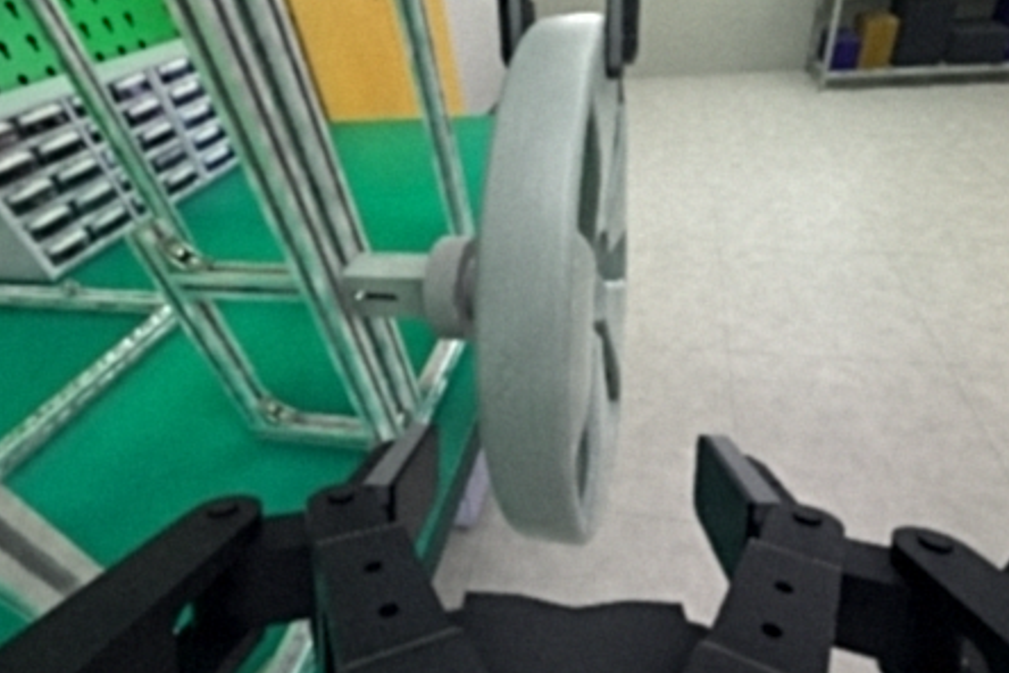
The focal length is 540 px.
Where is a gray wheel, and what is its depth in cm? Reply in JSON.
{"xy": [562, 264], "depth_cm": 18.4}
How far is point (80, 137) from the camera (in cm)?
82.4
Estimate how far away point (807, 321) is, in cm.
175.5
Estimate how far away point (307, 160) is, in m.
0.33
